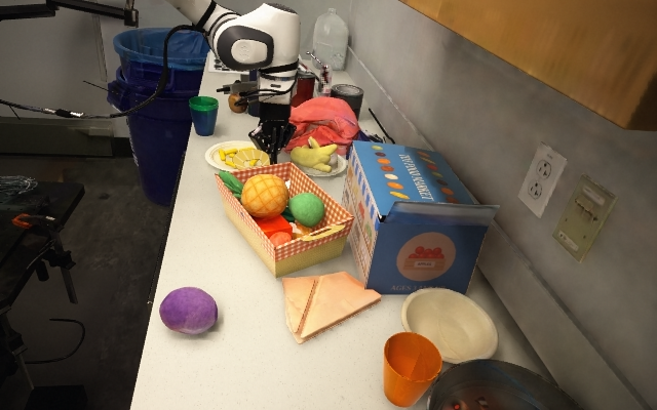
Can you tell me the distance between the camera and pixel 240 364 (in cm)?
62.5

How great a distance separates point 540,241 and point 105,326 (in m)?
1.626

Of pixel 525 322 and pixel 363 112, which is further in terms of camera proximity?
pixel 363 112

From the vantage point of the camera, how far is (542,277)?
28.19 inches

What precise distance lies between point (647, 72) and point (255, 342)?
1.987ft

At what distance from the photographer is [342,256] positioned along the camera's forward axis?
858 mm

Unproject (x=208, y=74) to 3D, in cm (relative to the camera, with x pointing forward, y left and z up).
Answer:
(169.8, 47.0, 51.5)

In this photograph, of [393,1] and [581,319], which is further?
[393,1]

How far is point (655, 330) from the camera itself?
52.3 cm

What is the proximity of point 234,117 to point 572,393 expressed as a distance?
3.723 ft

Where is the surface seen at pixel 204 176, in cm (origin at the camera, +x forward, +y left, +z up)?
(104.8, 30.0, 6.9)

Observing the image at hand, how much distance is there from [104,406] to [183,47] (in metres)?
1.828

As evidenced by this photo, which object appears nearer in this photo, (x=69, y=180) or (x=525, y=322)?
(x=525, y=322)

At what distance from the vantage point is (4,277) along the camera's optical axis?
82.0 centimetres

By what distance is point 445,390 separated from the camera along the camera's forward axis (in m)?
0.614

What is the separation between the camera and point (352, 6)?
1911 millimetres

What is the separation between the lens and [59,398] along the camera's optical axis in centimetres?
129.9
